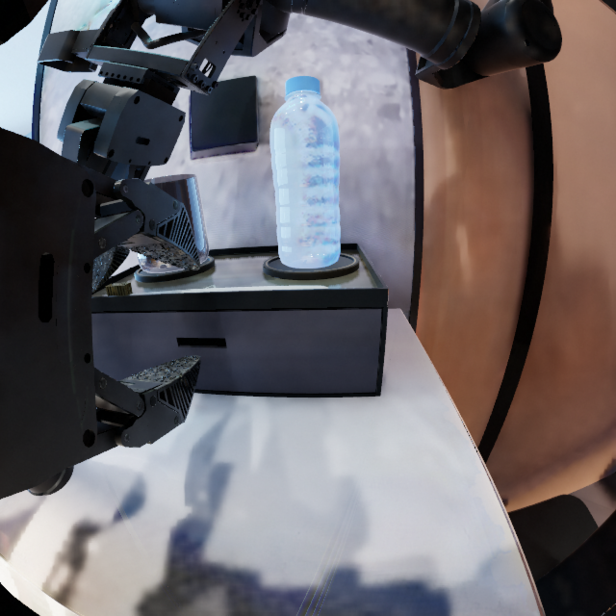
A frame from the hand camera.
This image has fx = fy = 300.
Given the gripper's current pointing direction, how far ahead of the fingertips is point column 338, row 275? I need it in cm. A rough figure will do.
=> around 5 cm
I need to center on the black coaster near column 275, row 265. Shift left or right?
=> right
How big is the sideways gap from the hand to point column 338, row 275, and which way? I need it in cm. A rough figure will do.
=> right: 10 cm
